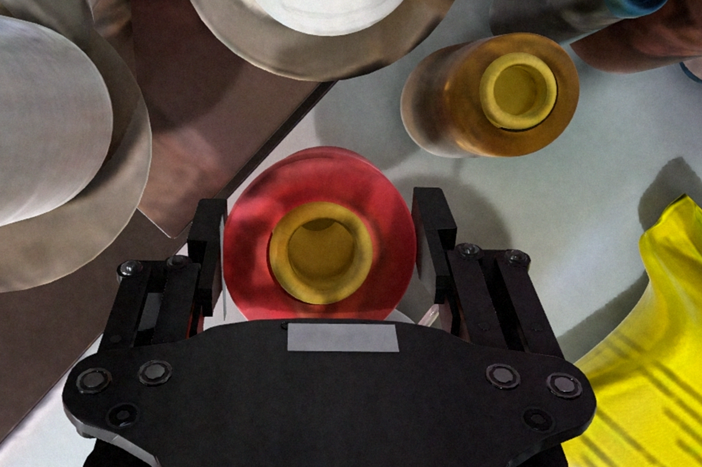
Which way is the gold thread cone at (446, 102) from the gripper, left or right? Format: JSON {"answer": "right"}
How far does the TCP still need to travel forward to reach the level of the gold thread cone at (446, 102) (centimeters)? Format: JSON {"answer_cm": 6.4}
